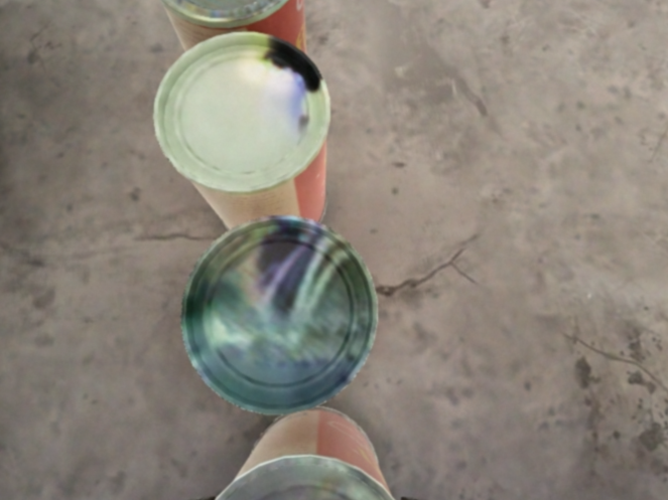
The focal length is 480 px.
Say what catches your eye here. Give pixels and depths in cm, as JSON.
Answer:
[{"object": "small can", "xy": [296, 293], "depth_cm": 12.8}]

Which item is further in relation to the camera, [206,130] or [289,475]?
[206,130]

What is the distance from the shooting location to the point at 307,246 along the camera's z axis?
131 mm

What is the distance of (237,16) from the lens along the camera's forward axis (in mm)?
139

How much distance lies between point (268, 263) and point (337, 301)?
2.1cm

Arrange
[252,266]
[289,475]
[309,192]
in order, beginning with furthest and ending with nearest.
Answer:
[309,192], [252,266], [289,475]

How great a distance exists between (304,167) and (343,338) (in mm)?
48

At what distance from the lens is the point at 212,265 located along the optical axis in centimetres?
12.9

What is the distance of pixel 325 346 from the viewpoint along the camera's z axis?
0.413 ft

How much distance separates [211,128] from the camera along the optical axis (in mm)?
136

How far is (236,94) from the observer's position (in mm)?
138

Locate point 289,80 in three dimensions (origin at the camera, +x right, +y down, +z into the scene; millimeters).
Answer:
(-14, -51, 139)

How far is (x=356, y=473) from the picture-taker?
0.348ft

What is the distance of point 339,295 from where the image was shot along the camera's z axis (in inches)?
5.06

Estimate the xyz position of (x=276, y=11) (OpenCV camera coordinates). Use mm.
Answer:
(-19, -76, 146)

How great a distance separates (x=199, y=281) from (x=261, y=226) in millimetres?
22
